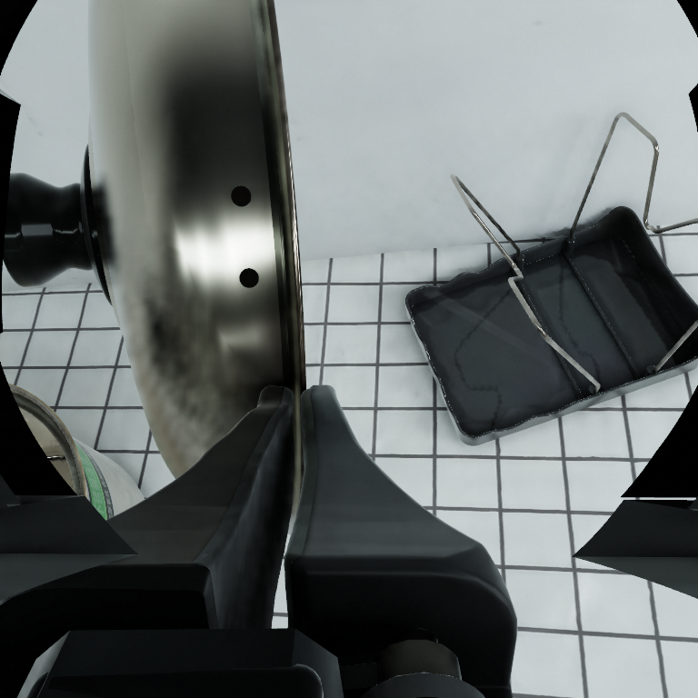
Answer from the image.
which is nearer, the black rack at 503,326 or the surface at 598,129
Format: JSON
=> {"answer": "surface at 598,129"}
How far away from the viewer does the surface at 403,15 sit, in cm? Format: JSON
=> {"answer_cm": 35.8}
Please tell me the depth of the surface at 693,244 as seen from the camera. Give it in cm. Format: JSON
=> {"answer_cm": 52.2}
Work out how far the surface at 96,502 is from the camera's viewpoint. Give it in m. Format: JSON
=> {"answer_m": 0.401}
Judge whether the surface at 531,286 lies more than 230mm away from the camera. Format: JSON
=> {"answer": true}
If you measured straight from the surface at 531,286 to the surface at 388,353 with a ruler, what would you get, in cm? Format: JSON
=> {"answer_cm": 13.4}
